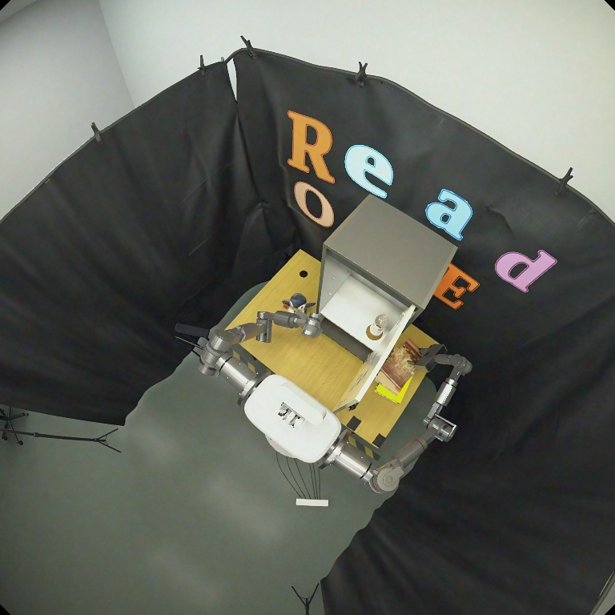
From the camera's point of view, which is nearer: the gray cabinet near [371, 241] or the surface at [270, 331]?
gray cabinet near [371, 241]
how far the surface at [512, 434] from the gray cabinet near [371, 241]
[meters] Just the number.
1.283
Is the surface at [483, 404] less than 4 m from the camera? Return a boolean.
true
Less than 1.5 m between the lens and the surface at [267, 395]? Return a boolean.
true
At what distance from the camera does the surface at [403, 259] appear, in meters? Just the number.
0.957
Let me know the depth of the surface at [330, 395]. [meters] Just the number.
1.685
